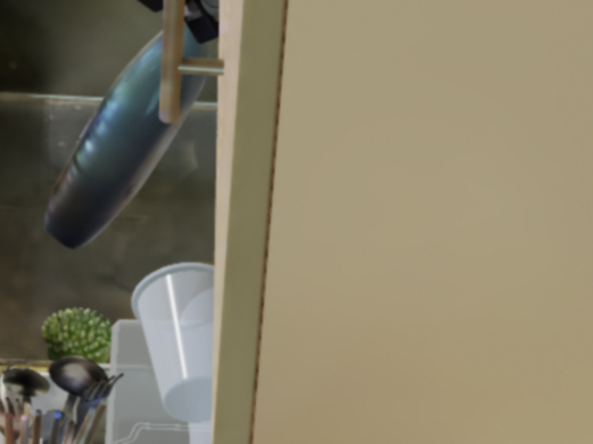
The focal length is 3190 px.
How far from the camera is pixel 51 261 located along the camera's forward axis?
2.856 metres

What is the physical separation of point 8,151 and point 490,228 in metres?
1.494

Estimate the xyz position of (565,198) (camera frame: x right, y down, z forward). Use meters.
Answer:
(0.127, -0.011, 1.504)

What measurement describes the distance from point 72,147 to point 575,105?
1.547 m

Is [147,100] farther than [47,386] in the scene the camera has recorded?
Yes

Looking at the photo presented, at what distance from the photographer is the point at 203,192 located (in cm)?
294.3

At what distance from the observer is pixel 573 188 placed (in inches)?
59.07

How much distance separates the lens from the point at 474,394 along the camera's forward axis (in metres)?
1.588

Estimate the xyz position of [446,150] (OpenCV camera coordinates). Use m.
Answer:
(0.070, -0.033, 1.484)

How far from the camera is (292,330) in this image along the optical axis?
1559mm

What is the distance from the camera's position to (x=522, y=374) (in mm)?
1579

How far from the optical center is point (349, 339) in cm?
156.3

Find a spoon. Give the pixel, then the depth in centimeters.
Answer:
(13,381), 222.9 centimeters

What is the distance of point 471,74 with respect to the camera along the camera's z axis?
4.774 ft

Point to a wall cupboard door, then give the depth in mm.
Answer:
(244,255), 1528 mm

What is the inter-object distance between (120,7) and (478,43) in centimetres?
153.5

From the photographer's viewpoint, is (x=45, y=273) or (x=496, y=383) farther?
(x=45, y=273)

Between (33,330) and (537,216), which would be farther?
(33,330)

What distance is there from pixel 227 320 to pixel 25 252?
4.342 ft
